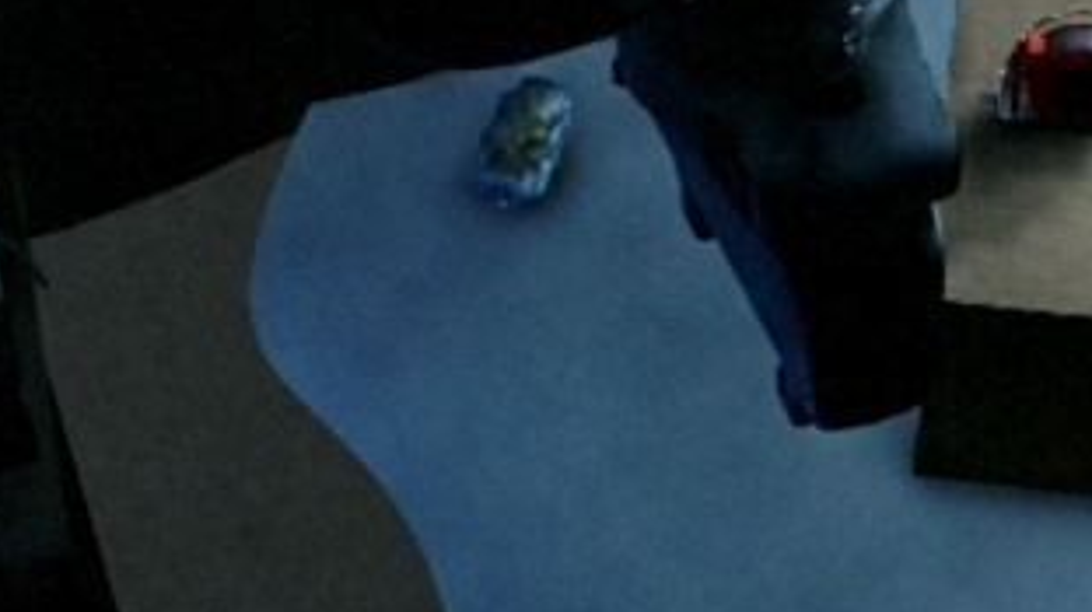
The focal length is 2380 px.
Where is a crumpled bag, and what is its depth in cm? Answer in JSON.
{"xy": [537, 131], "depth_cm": 129.3}
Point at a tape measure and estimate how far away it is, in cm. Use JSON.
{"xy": [1079, 64], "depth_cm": 112.2}
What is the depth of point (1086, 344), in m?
1.073
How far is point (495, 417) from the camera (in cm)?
118.6
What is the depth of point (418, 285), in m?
1.256
